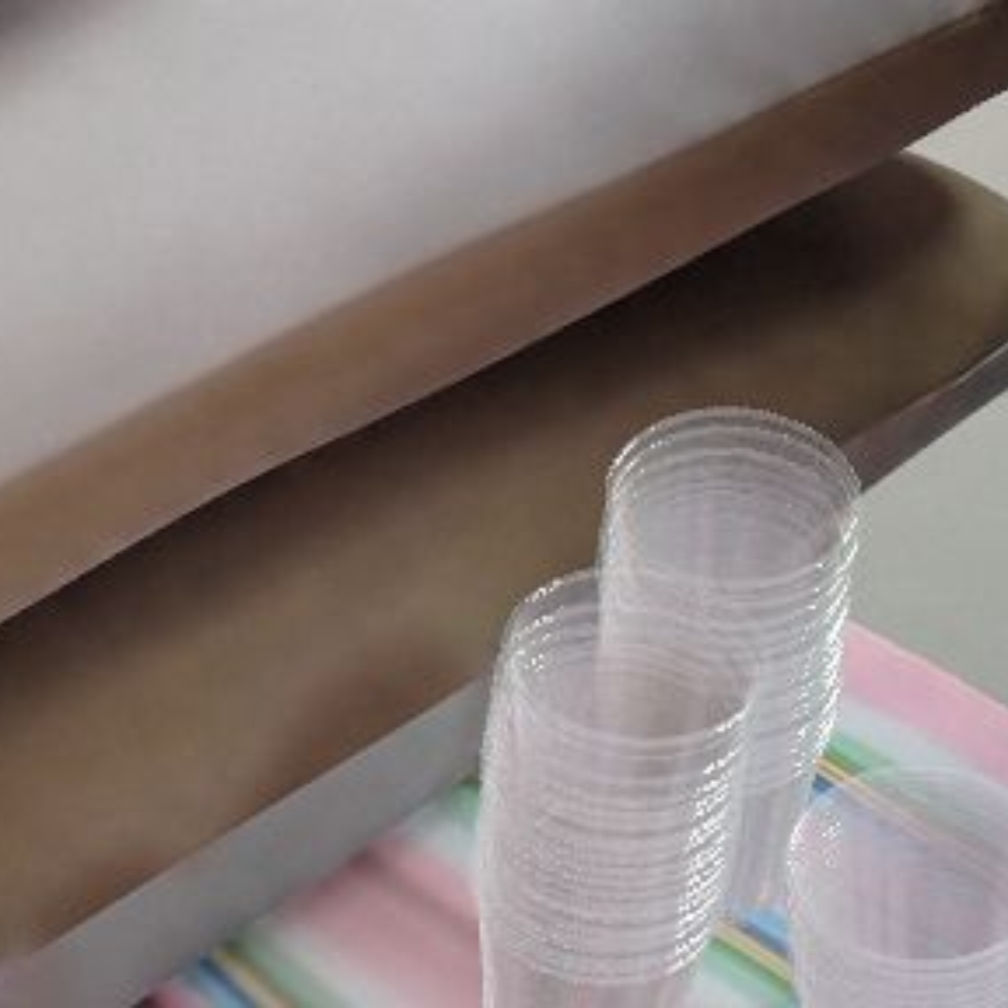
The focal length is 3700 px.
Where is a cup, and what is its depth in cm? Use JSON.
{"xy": [733, 488], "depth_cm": 100.5}
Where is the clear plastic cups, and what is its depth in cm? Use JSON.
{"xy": [971, 890], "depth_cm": 95.5}
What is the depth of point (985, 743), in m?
1.10
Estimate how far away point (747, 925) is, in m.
1.06
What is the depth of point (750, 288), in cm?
112.7
